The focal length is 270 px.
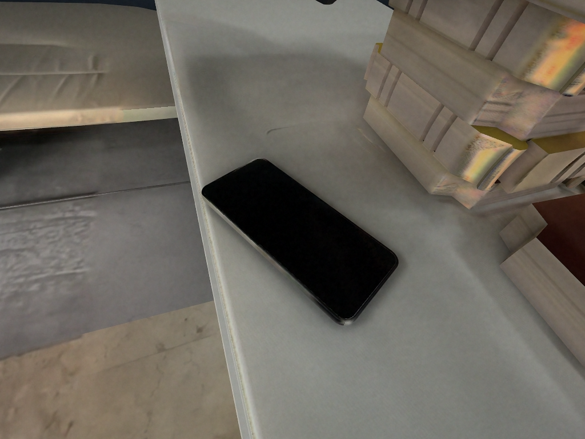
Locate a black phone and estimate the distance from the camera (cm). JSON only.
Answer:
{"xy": [313, 247], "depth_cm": 21.8}

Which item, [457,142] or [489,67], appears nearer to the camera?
[489,67]

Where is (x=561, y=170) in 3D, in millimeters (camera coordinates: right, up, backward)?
(247, 45, -248)

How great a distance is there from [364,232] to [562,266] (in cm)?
13.8

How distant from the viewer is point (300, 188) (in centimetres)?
25.8

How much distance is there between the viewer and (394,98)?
0.302 m

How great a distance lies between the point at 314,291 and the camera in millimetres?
194

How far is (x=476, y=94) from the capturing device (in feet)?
0.717

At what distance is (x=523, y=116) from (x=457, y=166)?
0.056 m

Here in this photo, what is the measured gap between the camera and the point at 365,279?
204 mm

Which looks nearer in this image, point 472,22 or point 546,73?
point 546,73

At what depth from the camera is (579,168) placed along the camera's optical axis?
0.260 meters

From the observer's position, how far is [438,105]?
25.3cm

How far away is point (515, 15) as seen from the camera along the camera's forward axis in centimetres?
18.4

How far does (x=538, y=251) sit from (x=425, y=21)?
21.7 cm

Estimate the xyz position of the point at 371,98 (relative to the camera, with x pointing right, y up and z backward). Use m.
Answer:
(0.101, 0.154, -0.343)

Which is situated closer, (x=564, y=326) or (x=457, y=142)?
(x=564, y=326)

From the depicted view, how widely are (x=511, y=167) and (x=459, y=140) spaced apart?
51 millimetres
